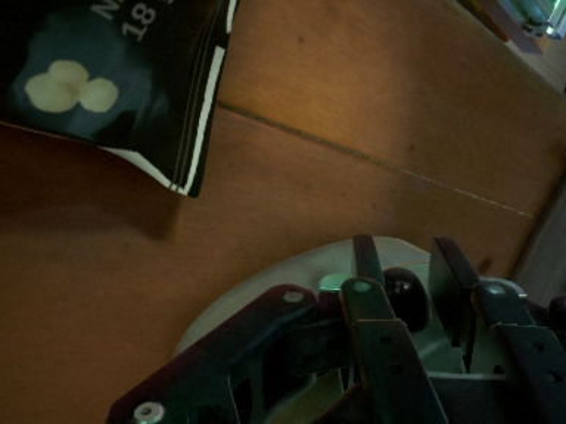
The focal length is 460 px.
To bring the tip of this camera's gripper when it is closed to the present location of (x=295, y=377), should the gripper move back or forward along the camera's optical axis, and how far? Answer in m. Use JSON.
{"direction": "back", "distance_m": 0.045}

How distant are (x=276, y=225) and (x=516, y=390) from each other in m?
0.134

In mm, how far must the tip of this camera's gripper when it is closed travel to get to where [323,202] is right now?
59

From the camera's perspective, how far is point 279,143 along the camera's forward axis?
0.191 m

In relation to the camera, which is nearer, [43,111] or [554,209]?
[43,111]

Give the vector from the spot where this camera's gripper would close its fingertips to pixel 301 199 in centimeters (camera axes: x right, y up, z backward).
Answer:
(-3.5, 2.4, -4.1)

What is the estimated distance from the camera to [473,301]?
12.0 centimetres

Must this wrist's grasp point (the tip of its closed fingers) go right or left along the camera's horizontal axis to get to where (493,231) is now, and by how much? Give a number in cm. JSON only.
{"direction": "right", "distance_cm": 10.3}

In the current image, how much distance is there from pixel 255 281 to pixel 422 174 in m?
0.115

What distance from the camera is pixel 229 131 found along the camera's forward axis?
0.177 metres

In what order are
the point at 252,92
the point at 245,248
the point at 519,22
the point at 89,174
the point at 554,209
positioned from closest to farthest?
the point at 89,174 < the point at 252,92 < the point at 245,248 < the point at 554,209 < the point at 519,22

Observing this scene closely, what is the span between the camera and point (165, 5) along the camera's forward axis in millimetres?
115

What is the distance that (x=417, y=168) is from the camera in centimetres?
24.5

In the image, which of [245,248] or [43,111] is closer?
[43,111]

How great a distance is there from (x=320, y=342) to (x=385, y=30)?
142mm

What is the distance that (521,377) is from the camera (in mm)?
84

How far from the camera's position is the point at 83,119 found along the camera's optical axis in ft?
0.405

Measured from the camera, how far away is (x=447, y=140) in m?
0.250

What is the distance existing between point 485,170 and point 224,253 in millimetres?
177

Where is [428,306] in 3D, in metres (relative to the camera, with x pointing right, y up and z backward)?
(0.052, -0.034, -0.162)

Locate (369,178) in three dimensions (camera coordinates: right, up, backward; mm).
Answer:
(43, 16, -228)

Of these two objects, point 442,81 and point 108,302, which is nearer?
point 108,302

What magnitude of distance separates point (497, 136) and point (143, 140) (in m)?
0.220

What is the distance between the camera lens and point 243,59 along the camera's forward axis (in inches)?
6.67

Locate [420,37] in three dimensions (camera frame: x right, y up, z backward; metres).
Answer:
(0.064, 0.081, -0.211)

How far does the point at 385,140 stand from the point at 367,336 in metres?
0.146

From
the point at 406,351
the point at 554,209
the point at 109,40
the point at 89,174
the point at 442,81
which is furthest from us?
the point at 554,209
